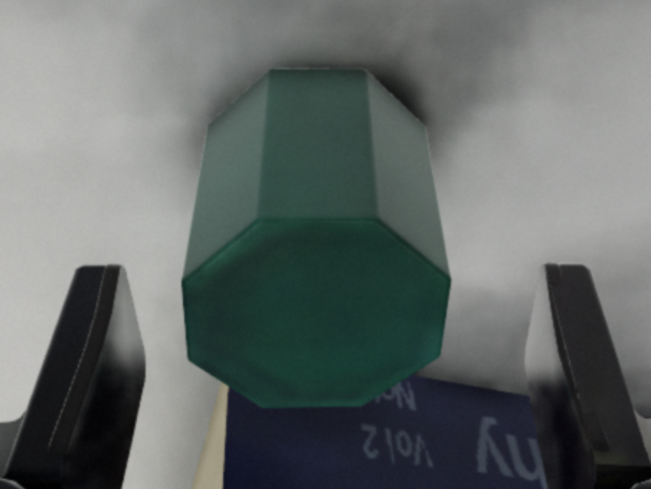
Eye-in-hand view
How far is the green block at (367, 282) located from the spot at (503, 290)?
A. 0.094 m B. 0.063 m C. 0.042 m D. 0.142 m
B. 0.063 m

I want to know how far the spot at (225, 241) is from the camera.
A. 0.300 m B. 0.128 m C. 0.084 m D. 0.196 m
B. 0.128 m

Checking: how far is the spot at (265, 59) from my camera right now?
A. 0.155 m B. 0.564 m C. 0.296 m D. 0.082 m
A. 0.155 m

